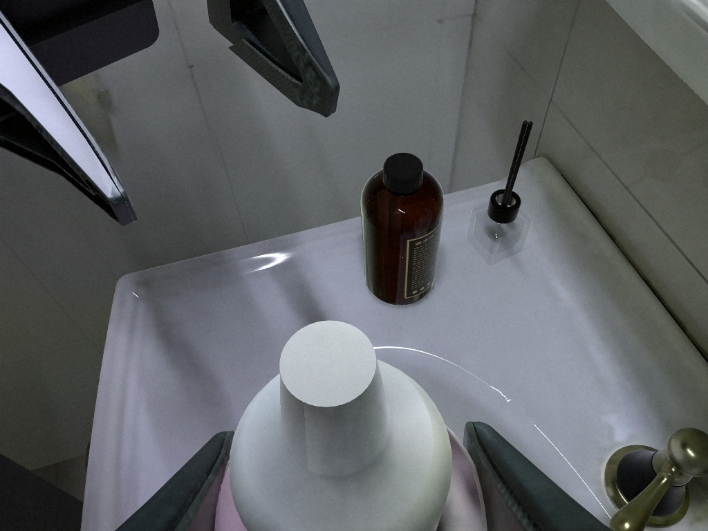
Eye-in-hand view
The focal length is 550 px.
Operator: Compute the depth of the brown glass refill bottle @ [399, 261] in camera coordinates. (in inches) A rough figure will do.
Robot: ~18 inches
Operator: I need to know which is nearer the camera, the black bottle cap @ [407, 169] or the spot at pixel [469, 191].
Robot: the black bottle cap @ [407, 169]
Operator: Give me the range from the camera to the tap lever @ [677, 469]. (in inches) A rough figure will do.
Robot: ~14 inches
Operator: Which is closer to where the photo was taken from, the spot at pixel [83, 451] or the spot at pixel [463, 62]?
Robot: the spot at pixel [463, 62]
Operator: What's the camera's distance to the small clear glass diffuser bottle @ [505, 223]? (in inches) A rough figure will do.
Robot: ~21 inches
